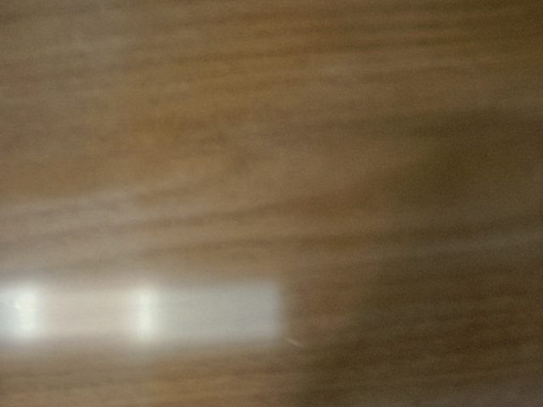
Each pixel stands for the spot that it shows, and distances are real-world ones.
The distance of pixel (542, 59) from pixel (446, 91) is about 3.1 cm.
The depth of pixel (446, 91) is 18.6 cm.
Pixel (393, 86) lies at roughly 18.6 cm from the camera.
distance from pixel (1, 103) to pixel (534, 101) is roughly 16.9 cm
Pixel (393, 86) and pixel (308, 14) sit about 3.5 cm from each other.
The estimated depth of pixel (1, 103) from the camera is 18.9 cm.
